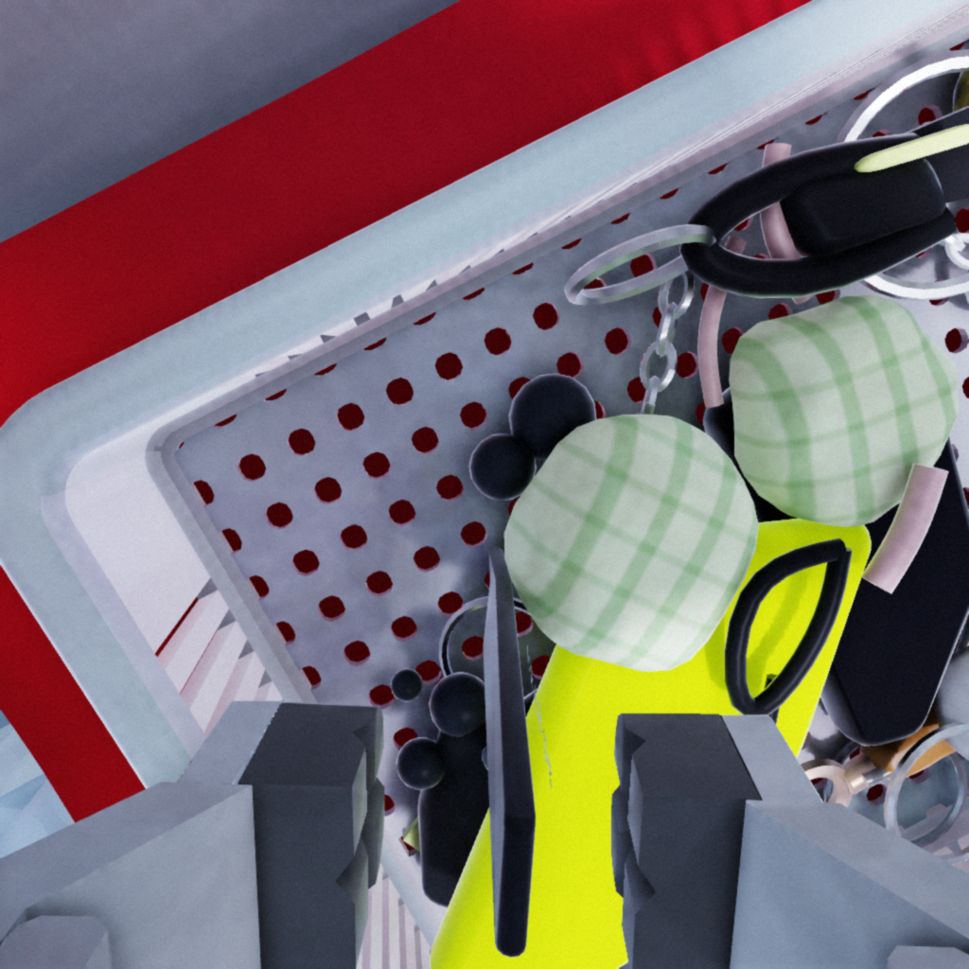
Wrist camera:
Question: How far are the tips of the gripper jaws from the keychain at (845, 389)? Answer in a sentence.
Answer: The distance from the fingertips to the keychain at (845, 389) is 6.8 cm.

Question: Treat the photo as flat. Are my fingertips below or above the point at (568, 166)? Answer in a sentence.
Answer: The fingertips appear below the point at (568, 166) in the photo.

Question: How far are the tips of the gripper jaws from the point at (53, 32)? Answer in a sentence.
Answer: The distance from the fingertips to the point at (53, 32) is 11.2 cm.

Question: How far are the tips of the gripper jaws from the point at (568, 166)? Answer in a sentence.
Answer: The distance from the fingertips to the point at (568, 166) is 6.6 cm.

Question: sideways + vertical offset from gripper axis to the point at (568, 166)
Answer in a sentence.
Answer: The sideways and vertical offset from the gripper's axis to the point at (568, 166) is 0.7 cm right and 6.2 cm up.

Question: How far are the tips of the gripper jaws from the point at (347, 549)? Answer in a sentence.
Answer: The distance from the fingertips to the point at (347, 549) is 6.6 cm.

